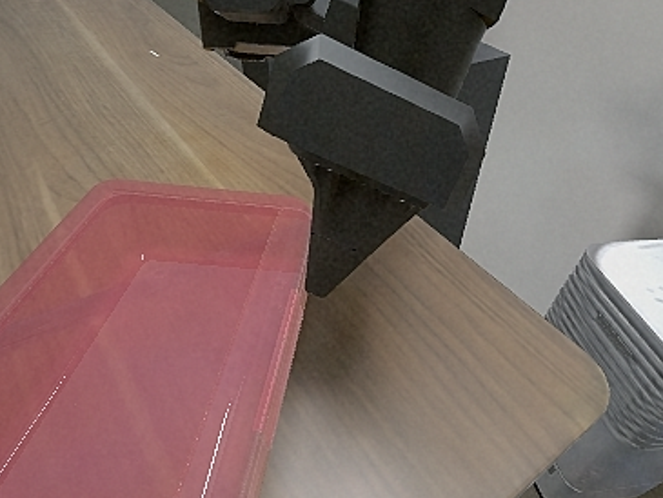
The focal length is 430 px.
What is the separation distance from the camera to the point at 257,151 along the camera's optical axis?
0.403m

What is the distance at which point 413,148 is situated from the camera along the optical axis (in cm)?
11.7

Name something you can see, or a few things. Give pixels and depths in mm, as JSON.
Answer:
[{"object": "translucent pink container", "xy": [28, 468], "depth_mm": 141}]

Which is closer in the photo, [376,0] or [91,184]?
[376,0]

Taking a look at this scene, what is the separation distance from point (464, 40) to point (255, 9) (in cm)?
7.8

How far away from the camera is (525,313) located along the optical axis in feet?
0.824

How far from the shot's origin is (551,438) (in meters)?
0.188

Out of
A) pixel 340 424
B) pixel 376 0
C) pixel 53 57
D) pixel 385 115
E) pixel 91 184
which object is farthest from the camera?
pixel 53 57

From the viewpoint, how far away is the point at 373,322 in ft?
0.824

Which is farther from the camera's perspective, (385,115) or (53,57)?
(53,57)

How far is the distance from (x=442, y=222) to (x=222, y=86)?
0.432m

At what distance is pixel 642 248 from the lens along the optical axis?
0.704 metres

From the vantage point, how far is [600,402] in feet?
0.660

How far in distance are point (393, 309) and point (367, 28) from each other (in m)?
0.150

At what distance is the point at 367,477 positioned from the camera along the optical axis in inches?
7.17

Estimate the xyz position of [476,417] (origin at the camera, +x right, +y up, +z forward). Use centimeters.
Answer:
(7.8, -8.7, 20.0)

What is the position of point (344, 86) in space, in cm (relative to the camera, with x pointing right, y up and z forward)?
(0.6, 4.0, 11.5)

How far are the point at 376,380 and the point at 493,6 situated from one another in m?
0.175
